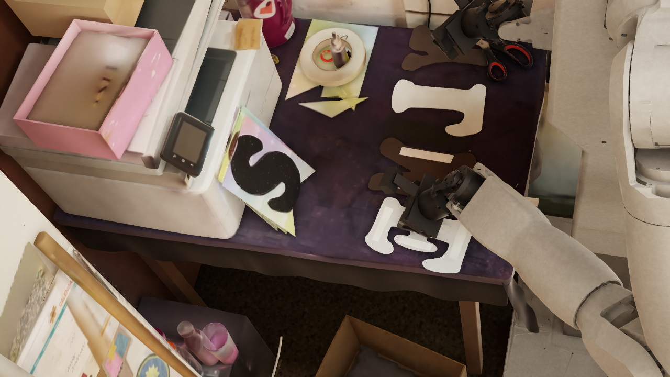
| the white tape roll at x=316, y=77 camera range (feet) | 6.4 |
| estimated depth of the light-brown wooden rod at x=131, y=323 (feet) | 5.1 |
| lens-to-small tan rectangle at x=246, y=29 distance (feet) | 5.9 |
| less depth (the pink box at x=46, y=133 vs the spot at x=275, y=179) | pink box at x=46, y=133 |
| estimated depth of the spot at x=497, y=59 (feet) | 6.3 |
